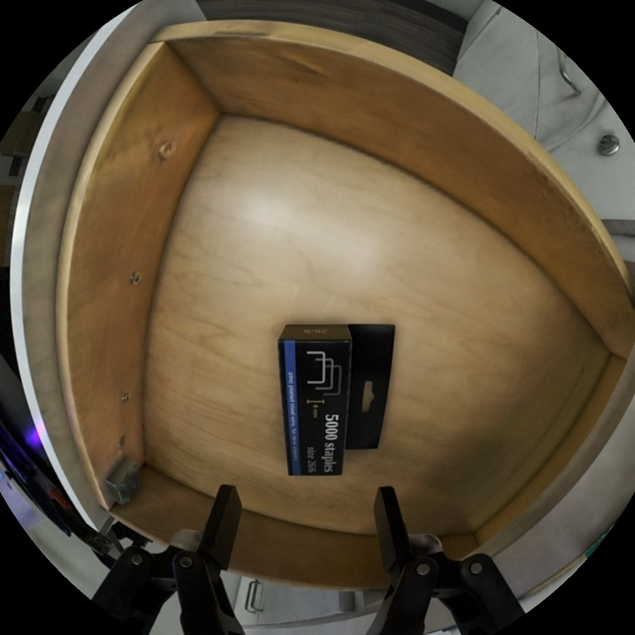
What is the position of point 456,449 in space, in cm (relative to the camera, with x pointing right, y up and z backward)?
(13.3, -12.7, -19.1)

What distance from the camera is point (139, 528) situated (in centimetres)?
13.5

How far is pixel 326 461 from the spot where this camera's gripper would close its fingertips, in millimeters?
60

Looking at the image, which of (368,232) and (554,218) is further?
(368,232)

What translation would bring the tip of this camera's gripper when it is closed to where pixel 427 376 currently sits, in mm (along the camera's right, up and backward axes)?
(87, 38, -73)

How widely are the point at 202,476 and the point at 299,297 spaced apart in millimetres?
216

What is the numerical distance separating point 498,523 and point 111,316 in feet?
1.739

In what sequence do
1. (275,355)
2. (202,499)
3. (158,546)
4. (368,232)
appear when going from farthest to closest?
(158,546) → (202,499) → (275,355) → (368,232)

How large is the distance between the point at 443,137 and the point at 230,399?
8.37 inches

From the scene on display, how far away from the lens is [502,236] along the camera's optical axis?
0.467ft

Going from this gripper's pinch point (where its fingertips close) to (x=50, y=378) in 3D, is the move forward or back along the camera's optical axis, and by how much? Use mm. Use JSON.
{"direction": "back", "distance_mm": 18}

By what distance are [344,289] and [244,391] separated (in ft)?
0.341

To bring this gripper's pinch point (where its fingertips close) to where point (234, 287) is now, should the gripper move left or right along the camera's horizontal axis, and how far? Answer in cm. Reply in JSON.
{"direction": "left", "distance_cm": 5.0}

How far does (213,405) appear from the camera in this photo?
181 mm

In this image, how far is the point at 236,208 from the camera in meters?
0.143

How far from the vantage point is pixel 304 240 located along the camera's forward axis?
148 mm

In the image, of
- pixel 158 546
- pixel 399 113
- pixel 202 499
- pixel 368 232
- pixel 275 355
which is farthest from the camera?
pixel 158 546

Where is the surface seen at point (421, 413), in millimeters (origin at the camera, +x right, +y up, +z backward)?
(84, -77, -179)

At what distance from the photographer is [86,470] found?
111 mm

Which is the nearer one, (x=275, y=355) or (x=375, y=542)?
(x=275, y=355)

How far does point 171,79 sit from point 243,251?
0.116m

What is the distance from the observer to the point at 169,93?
0.242 feet

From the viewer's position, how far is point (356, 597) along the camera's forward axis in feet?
0.528

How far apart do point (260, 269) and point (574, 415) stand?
0.418 meters

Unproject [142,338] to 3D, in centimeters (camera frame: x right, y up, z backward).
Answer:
(-13.6, -1.6, -16.1)

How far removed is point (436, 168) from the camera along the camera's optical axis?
0.112 metres

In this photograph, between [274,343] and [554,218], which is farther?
[274,343]
